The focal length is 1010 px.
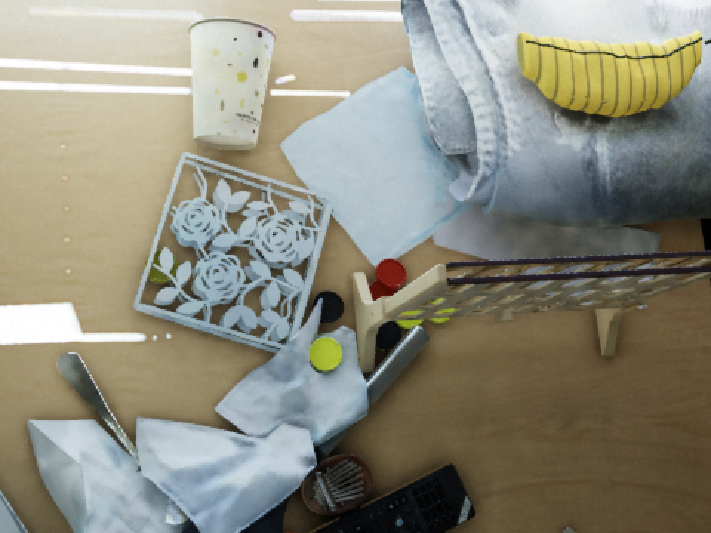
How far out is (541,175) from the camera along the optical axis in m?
0.98

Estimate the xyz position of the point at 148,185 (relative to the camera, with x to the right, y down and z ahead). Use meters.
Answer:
(-0.201, -0.078, 0.974)

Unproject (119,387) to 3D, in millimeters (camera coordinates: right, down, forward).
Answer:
(-219, 112, 929)

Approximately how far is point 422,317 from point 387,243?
105mm

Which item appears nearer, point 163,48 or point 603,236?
point 163,48

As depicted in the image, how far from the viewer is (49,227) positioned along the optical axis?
37.17 inches

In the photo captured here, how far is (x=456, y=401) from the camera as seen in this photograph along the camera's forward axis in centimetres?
100.0

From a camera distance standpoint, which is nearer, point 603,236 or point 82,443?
point 82,443

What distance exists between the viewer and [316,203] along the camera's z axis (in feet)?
3.31

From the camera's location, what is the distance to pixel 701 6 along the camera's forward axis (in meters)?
1.06

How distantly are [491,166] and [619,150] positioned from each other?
0.13 metres

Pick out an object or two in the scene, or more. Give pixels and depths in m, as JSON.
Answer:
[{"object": "openwork rose panel", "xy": [182, 273], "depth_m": 0.930}, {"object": "crumpled napkin", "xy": [203, 481], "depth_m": 0.900}, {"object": "crumpled paper", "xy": [261, 407], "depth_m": 0.946}, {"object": "patterned paper cup", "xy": [219, 46], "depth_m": 0.940}]

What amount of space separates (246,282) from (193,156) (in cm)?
13.1

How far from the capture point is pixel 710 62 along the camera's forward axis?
1044 millimetres

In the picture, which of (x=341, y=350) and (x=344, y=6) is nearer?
(x=341, y=350)

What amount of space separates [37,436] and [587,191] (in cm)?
56.6

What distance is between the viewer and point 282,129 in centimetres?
101.7

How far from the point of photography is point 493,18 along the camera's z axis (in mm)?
994
